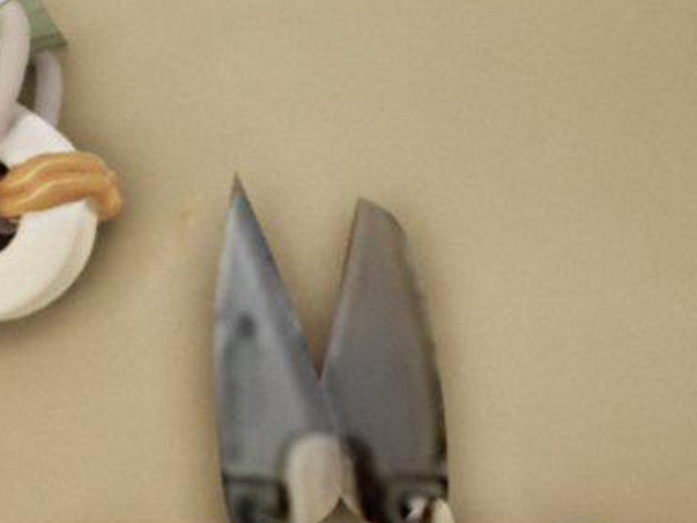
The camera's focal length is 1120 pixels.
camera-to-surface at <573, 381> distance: 13.1 cm.
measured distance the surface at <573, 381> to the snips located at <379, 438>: 2.5 cm.
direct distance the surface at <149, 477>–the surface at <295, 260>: 3.1 cm.
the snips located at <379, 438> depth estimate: 12.5 cm.
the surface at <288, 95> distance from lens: 13.8 cm.
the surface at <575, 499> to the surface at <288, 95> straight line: 5.9 cm.
